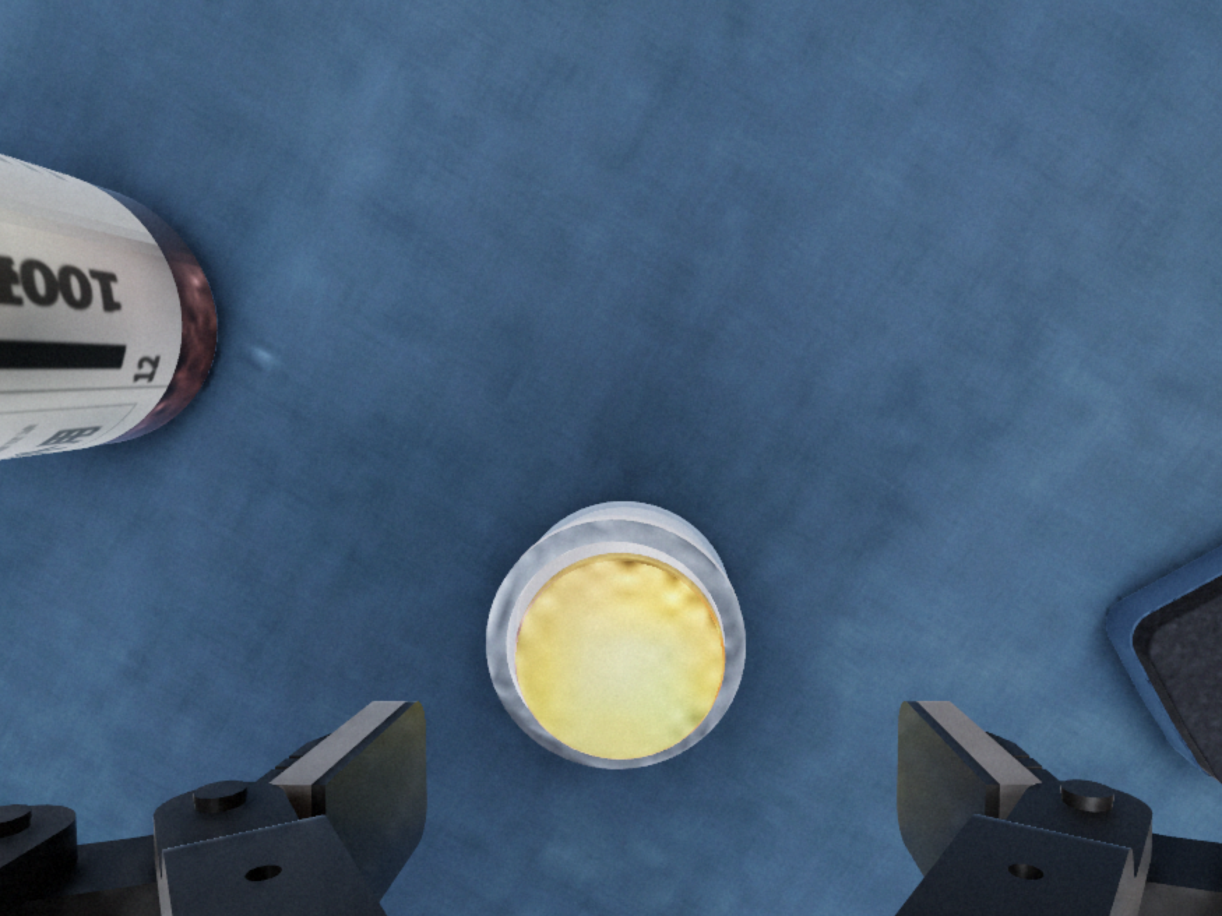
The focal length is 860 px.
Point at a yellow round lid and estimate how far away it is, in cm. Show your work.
Position in the image: (612, 651)
Endpoints: (514, 656), (724, 656)
Size in pixels = 724 - 514 = 210 px
Real size ≈ 4.7 cm
Distance from the camera = focal length · real size / size in pixels = 860 · 4.7 / 210 = 19.2 cm
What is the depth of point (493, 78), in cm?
21.7
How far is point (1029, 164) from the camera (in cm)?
22.1
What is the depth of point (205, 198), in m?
0.221
